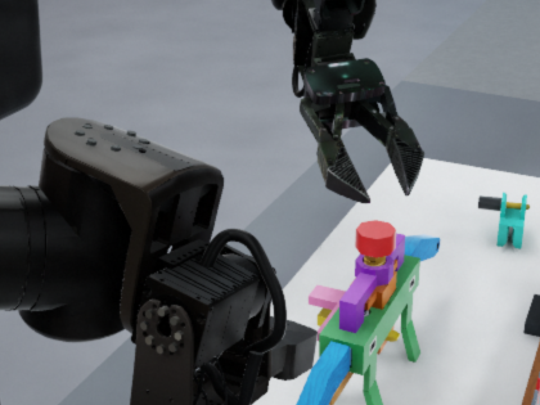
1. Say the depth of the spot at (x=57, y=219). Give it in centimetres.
~50.8 cm.
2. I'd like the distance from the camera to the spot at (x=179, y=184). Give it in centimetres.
~49.9 cm.
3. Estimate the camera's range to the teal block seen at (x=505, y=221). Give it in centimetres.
~108.6 cm.
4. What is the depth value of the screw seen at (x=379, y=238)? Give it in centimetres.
~78.0 cm.
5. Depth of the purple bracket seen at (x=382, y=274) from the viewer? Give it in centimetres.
~79.9 cm.
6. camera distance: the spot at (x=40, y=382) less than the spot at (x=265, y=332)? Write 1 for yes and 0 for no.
0
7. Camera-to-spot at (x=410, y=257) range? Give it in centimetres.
~88.2 cm.
